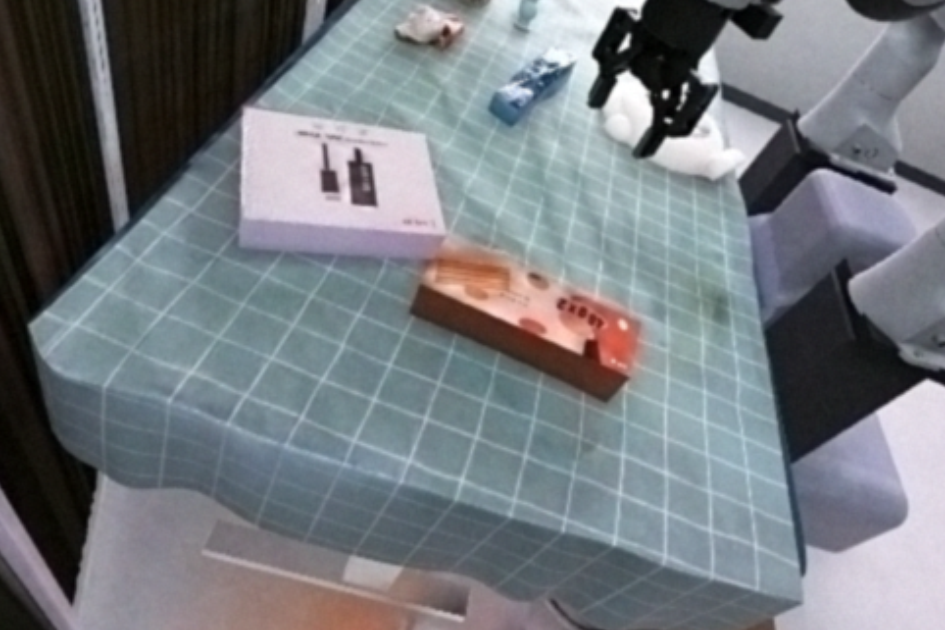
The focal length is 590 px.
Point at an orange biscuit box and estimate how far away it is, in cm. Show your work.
Location: (542, 330)
Endpoints: (425, 272), (633, 366)
Size in the image = sqrt((633 - 425)**2 + (366 - 272)**2) = 228 px
Real size ~ 21.8 cm
Depth = focal length * real size / size in the image = 590 * 21.8 / 228 = 56.4 cm
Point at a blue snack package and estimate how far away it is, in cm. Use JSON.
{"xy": [559, 65], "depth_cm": 95.6}
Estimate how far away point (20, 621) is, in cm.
55.8
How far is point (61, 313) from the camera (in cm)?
45.5
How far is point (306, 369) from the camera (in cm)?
50.8
